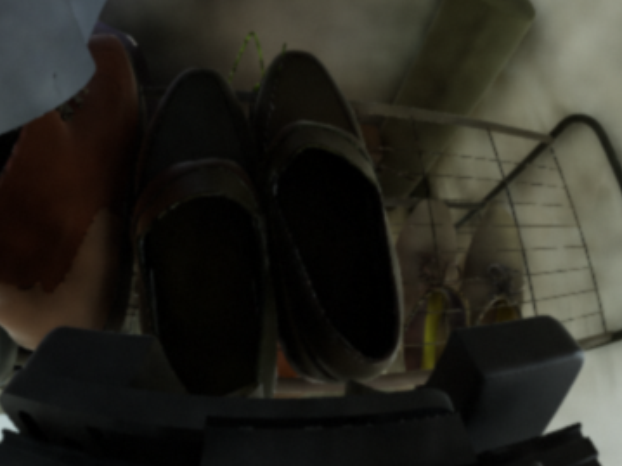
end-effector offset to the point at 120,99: Left by 143 millimeters, up by 100 millimeters, forward by 182 millimeters
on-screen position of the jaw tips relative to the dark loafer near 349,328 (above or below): Below
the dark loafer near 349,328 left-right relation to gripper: Right
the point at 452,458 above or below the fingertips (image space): Below
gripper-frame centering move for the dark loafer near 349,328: Right by 34 millimeters, down by 53 millimeters
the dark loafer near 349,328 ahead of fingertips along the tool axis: 99 millimeters
